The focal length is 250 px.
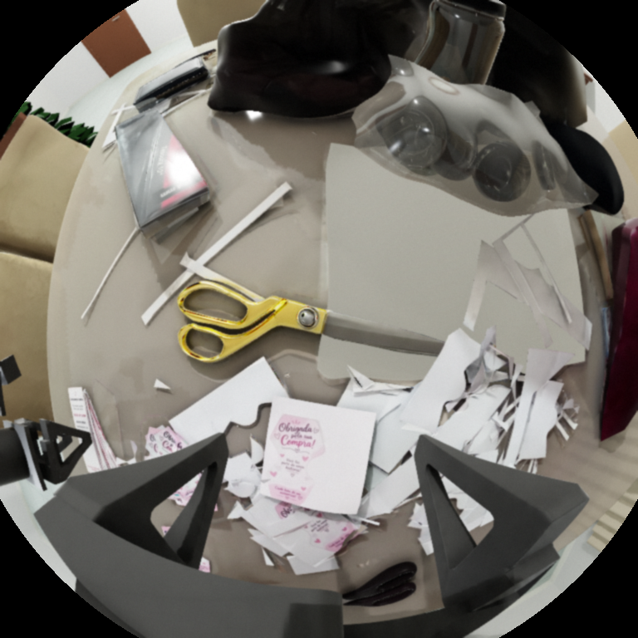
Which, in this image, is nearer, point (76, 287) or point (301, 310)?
point (301, 310)

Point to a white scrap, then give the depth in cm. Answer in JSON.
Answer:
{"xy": [237, 409], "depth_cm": 20.5}

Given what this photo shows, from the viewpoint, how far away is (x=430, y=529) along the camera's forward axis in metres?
0.070

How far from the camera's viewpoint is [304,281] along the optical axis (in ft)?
0.714

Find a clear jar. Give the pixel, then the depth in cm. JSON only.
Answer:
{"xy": [453, 71], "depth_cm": 14.6}

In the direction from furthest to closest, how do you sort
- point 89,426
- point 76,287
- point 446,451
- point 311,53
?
point 76,287 → point 89,426 → point 311,53 → point 446,451

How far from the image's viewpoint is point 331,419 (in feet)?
0.638

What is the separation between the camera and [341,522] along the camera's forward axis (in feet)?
0.606

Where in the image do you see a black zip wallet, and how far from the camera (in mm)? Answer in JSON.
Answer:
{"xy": [188, 69], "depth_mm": 244}

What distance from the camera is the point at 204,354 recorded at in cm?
21.6

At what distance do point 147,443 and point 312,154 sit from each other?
14.09 inches

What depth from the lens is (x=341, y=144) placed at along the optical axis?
234 millimetres

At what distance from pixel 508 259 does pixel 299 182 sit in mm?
228

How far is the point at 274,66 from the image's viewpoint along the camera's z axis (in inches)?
6.85

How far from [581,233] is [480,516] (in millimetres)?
394

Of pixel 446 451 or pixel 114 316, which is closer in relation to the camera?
pixel 446 451

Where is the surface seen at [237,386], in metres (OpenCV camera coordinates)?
(-0.072, 0.059, 0.208)

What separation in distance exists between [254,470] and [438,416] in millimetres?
172

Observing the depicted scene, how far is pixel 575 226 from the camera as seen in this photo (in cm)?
20.6

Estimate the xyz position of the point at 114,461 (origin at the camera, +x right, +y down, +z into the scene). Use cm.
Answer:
(-25.5, 17.7, 20.4)

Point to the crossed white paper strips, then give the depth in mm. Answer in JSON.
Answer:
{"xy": [197, 266], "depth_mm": 225}
